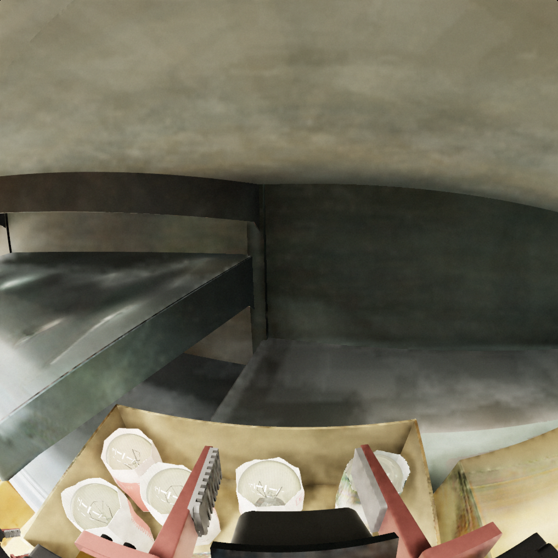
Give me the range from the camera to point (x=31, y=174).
9.3 centimeters.
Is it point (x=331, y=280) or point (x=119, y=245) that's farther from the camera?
Point (x=119, y=245).
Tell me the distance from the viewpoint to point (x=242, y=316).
54.1 centimeters.
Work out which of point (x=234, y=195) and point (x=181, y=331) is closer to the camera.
Point (x=181, y=331).
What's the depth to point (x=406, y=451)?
18.8 centimeters.
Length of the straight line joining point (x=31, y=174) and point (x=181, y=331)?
21.9 centimeters.
